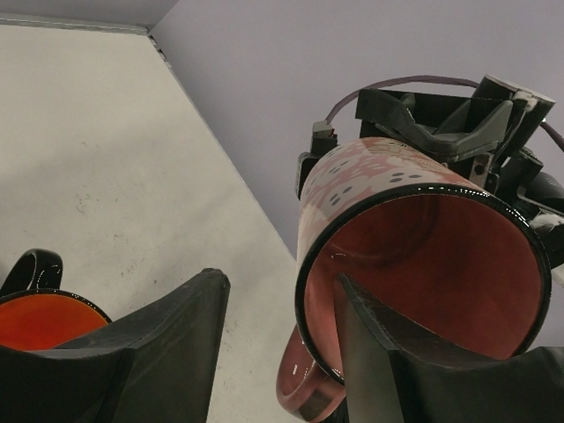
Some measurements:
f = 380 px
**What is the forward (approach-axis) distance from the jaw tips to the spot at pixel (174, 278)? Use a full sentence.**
The fingertips would draw even with the spot at pixel (174, 278) after a forward move of 7.6 inches.

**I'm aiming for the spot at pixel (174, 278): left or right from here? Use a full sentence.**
The lateral correction needed for the spot at pixel (174, 278) is to the left.

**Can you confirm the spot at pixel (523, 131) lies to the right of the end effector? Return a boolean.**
true

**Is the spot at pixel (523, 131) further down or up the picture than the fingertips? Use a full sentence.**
The spot at pixel (523, 131) is further up in the picture.

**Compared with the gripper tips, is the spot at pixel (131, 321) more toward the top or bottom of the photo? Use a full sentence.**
The spot at pixel (131, 321) is closer to the bottom edge than the gripper tips.

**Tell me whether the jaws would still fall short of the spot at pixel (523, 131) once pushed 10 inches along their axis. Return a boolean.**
false

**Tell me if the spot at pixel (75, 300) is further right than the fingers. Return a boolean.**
false

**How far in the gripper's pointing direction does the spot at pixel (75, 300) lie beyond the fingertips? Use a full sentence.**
The approach-axis offset between the TCP and the spot at pixel (75, 300) is 0.9 inches.

